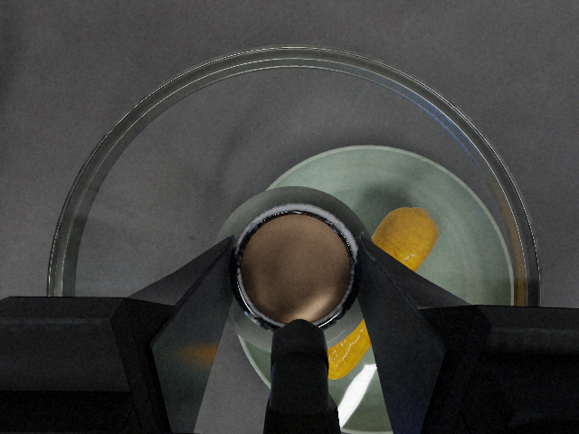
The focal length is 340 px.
<question>What depth would a depth sensor at the camera report for the point at column 221, row 5?</question>
<answer>0.293 meters</answer>
<question>The point at column 276, row 311 from the point at column 261, row 33, distance?</question>
<answer>0.257 meters</answer>
<question>Which object, the point at column 510, row 137 or the point at column 276, row 311, has more distance to the camera?</question>
<answer>The point at column 510, row 137</answer>
<question>Checking: how far is the point at column 279, row 11 from the point at column 221, row 5?</question>
<answer>0.050 meters</answer>
<question>the point at column 6, row 395 further than 0.03 meters from cam</question>
<answer>Yes</answer>
<question>What distance separates the point at column 279, row 11 from the camera?</question>
<answer>0.292 meters</answer>
<question>In three-dimensional space, how far apart are the point at column 207, row 42 and the point at column 510, row 137?</question>
<answer>0.261 meters</answer>
